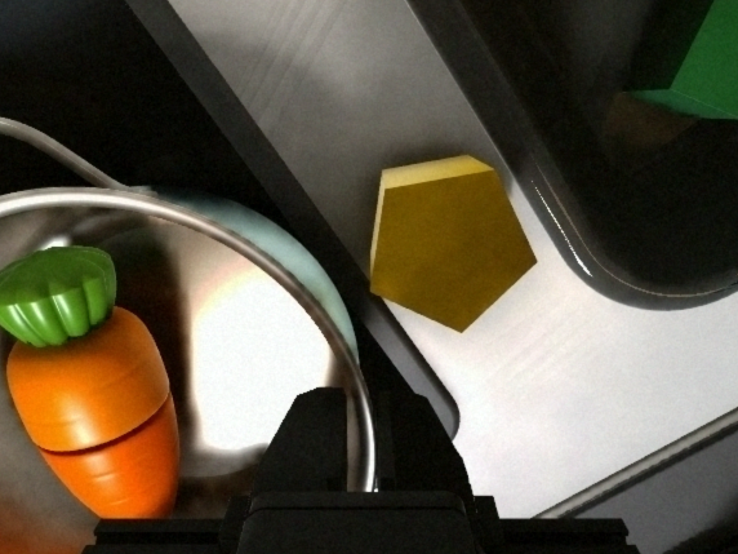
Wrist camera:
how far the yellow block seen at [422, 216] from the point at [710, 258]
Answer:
~0.106 meters
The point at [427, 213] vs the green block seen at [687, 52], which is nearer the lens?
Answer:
I'd say the point at [427, 213].
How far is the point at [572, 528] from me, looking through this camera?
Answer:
About 0.105 meters.
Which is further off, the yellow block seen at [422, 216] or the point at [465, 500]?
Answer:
The yellow block seen at [422, 216] is further away.
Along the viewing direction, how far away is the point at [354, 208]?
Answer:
Depth: 0.170 meters.
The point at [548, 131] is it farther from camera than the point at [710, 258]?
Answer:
Yep
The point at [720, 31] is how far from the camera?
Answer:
0.175 meters.
